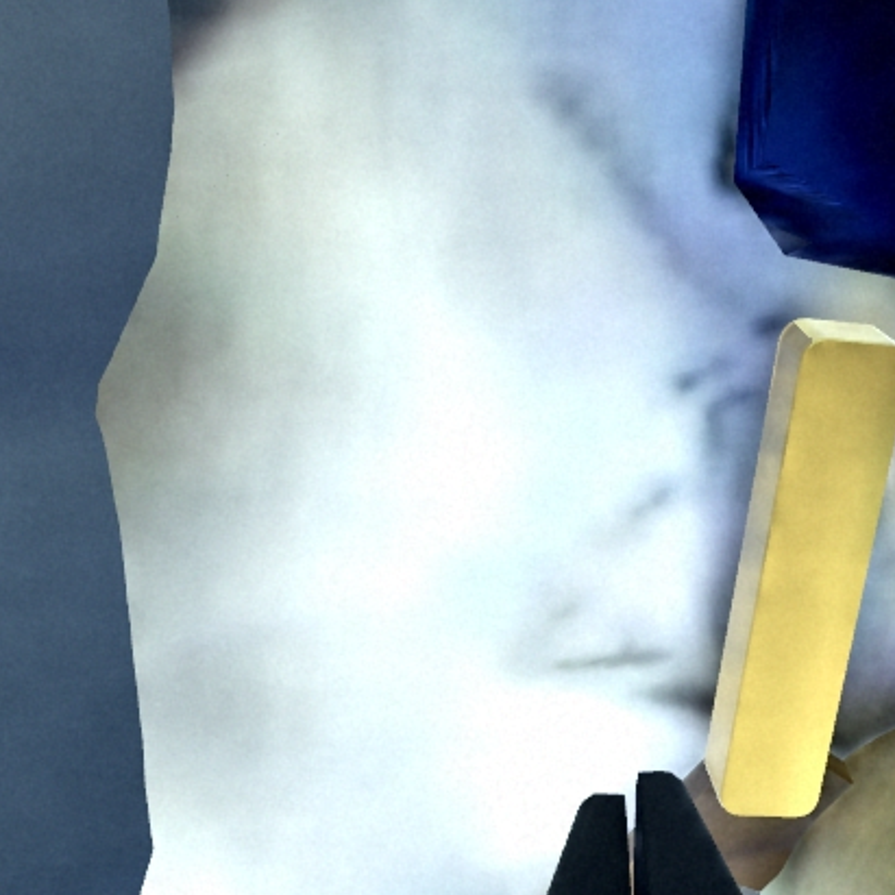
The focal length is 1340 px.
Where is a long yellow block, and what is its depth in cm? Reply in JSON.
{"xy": [861, 406], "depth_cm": 20.6}
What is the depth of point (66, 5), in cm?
10.3
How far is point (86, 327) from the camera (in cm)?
11.6
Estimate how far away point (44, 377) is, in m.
0.117
